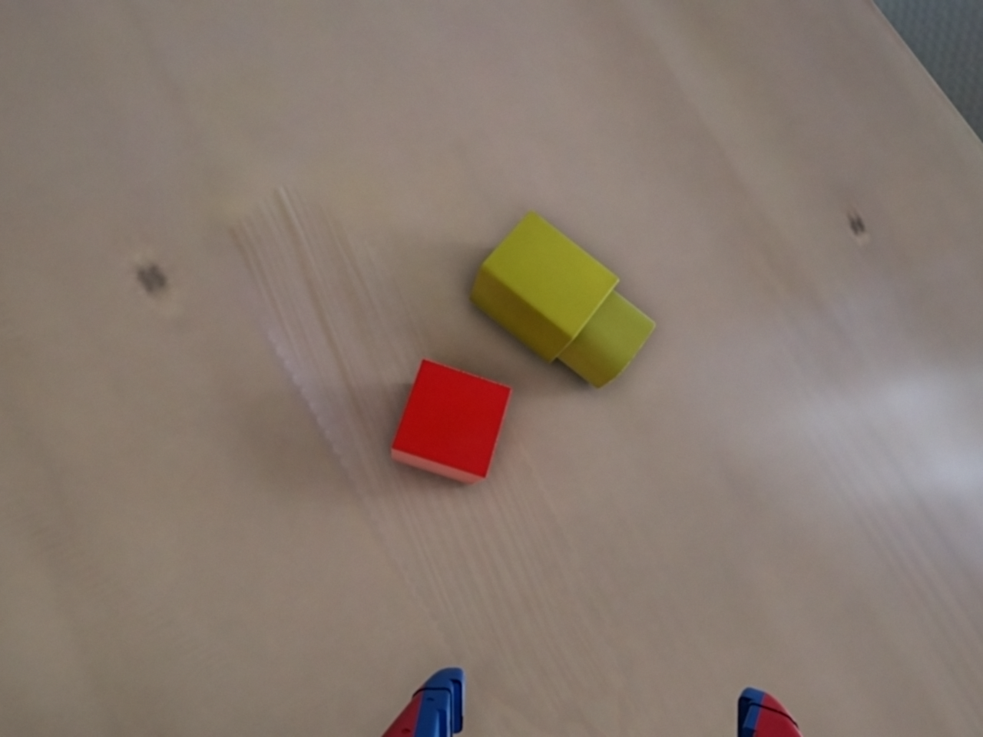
**How far do I shift left or right to line up with the red cube?
(1) left 23 mm
(2) right 23 mm**
(1) left 23 mm

**teleop check: sideways distance from claw to the hollow yellow block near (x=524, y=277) in mm?**
Right 5 mm.

**Determine whether pixel (x=41, y=611) or pixel (x=151, y=142) is closer to the gripper's fingertip.
(1) pixel (x=151, y=142)
(2) pixel (x=41, y=611)**
(2) pixel (x=41, y=611)

**Ignoring left-right and up-down, how far ahead of the fingers along the gripper's pointing direction is the red cube?
(1) 7 mm
(2) 45 mm
(3) 24 mm
(4) 13 mm**
(2) 45 mm

**what move, relative to the hand itself, reaches pixel (x=825, y=498)
(1) right 128 mm, up 12 mm and forward 92 mm
(2) left 128 mm, up 12 mm and forward 92 mm**
(1) right 128 mm, up 12 mm and forward 92 mm

**Find the depth of the hollow yellow block.
(1) 354 mm
(2) 672 mm
(3) 98 mm
(4) 186 mm**
(4) 186 mm

